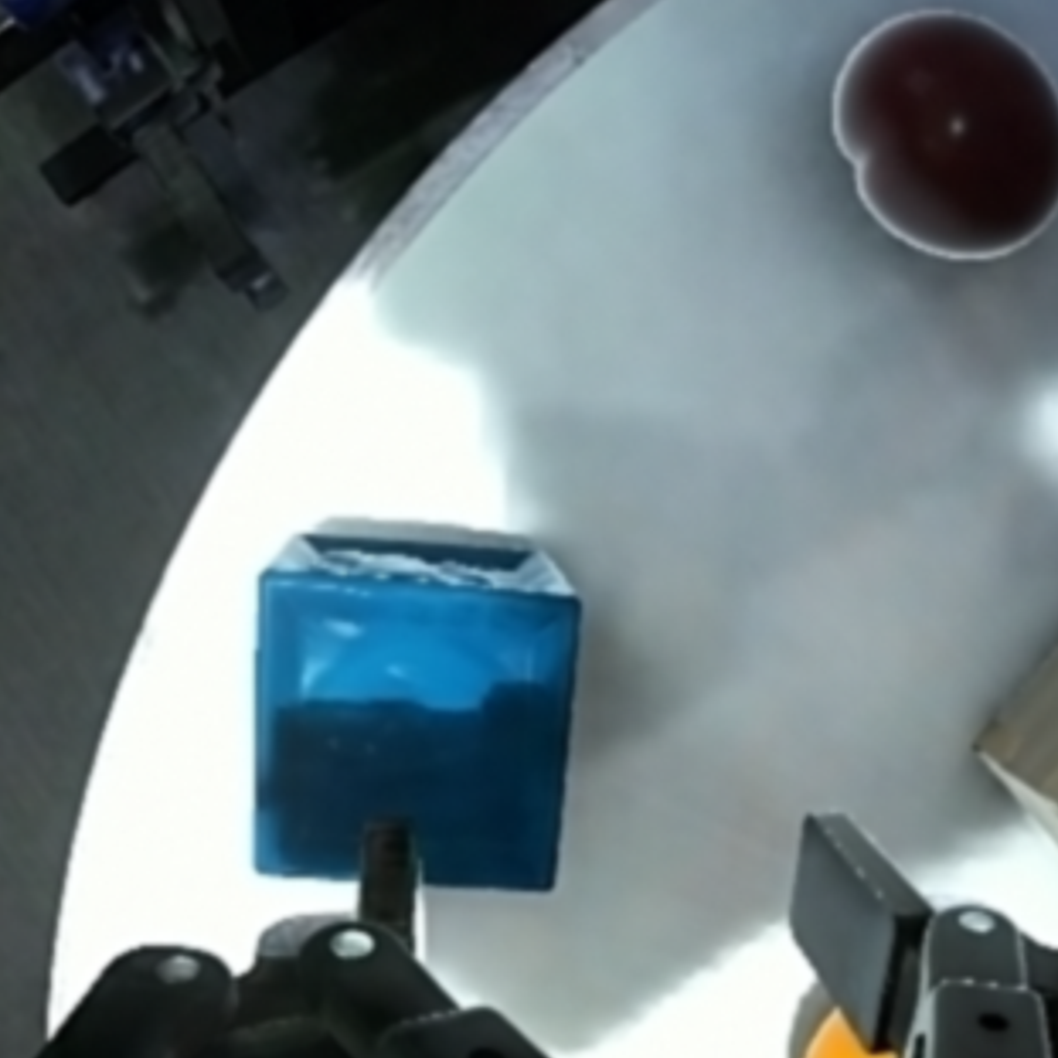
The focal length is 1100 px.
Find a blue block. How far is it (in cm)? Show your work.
Pixel: (403, 654)
Edges: (255, 703), (571, 723)
Apparent size = √((571 − 255)² + (723 − 703)²) = 317 px
Real size ≈ 5.4 cm
Depth = focal length × real size ÷ apparent size = 1100 × 5.4 ÷ 317 = 18.7 cm
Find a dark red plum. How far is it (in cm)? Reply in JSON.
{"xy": [988, 107], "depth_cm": 16.9}
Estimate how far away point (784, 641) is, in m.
0.24
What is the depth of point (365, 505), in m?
0.23
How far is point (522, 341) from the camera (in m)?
0.23
